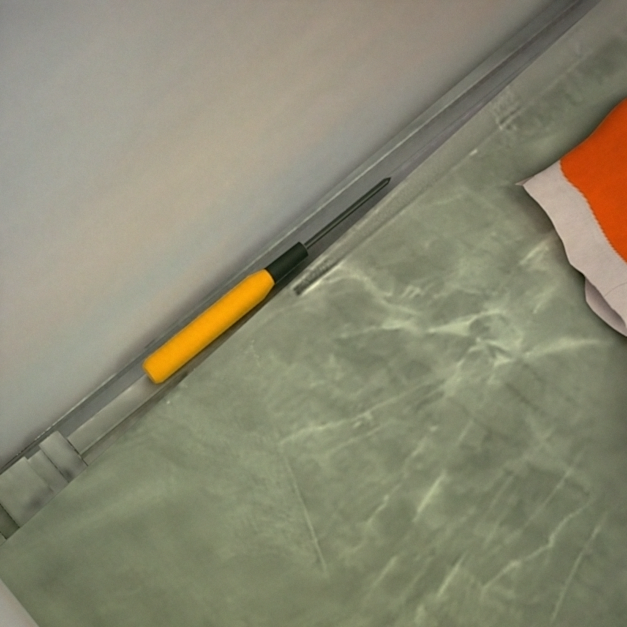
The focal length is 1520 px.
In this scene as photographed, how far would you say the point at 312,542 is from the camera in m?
0.673

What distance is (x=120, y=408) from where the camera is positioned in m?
0.708

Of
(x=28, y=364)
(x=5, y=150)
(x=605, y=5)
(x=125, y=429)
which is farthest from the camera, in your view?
(x=605, y=5)

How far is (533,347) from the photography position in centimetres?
70.7

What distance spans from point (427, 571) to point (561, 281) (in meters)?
0.153

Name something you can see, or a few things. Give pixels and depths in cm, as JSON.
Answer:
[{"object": "small yellow screwdriver", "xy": [204, 335], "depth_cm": 70.9}]

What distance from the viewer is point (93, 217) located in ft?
1.766

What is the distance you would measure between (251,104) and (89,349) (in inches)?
6.32

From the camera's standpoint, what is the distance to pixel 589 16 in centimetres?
76.4

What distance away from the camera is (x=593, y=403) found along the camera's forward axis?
0.700m

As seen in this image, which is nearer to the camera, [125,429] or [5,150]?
[5,150]

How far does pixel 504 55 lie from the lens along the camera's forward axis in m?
0.808

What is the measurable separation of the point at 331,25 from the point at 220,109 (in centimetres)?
5.7

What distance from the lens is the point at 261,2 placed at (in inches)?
19.56

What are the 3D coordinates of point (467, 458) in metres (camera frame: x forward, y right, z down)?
(0.689, 0.070, 0.066)

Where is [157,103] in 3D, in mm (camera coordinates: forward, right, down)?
(497, -51, -69)

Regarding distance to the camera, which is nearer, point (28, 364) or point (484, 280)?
point (28, 364)

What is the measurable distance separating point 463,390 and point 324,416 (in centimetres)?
6.6
